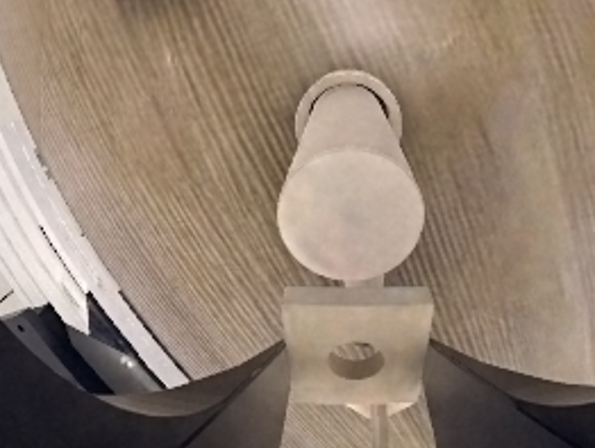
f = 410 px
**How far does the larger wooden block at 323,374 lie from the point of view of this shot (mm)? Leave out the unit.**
124

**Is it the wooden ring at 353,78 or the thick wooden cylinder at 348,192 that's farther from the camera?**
wooden ring

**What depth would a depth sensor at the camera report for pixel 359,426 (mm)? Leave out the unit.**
244

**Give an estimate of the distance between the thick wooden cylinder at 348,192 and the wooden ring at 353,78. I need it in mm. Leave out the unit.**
77

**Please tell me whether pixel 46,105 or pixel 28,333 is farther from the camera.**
pixel 28,333

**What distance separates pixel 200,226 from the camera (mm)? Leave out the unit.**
189

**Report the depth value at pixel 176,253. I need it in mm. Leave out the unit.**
198

